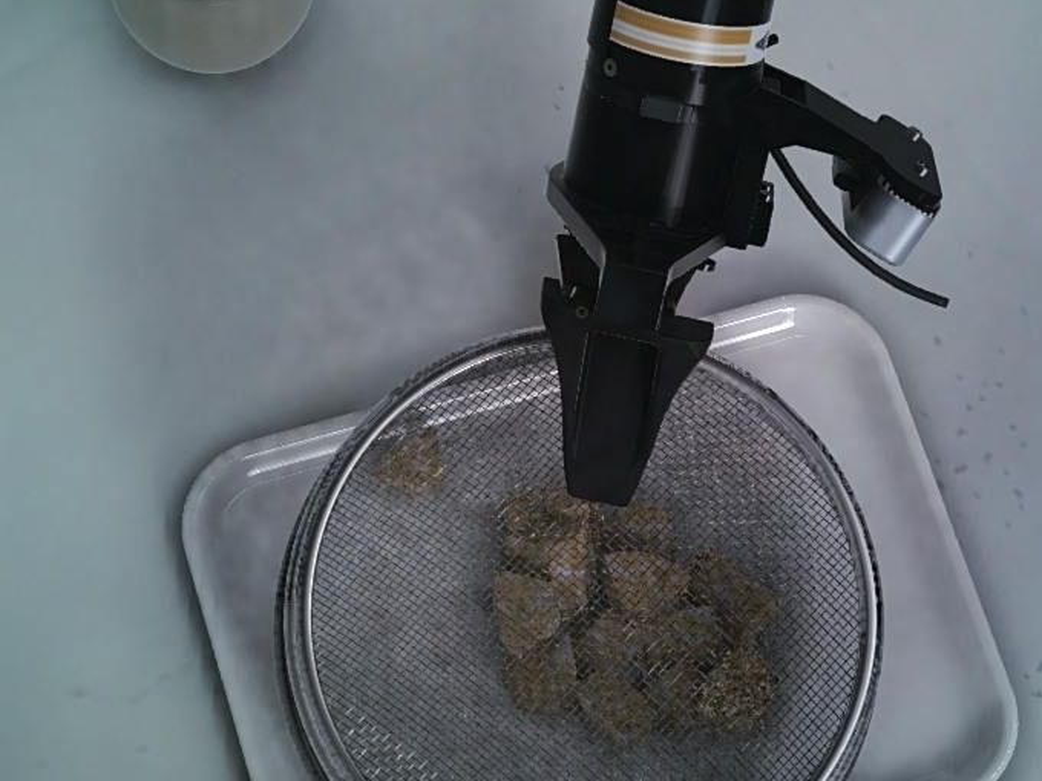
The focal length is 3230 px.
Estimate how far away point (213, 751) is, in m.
1.108
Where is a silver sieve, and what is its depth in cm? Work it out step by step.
Position in the image: (324, 752)
Edge pixels: (285, 552), (874, 552)
Apparent span = 874 - 285 = 589 px
Real span ≈ 19.5 cm
Depth = focal length × real span / apparent span = 3230 × 19.5 / 589 = 106.9 cm
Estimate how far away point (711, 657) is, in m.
1.114
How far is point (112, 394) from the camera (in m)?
1.150
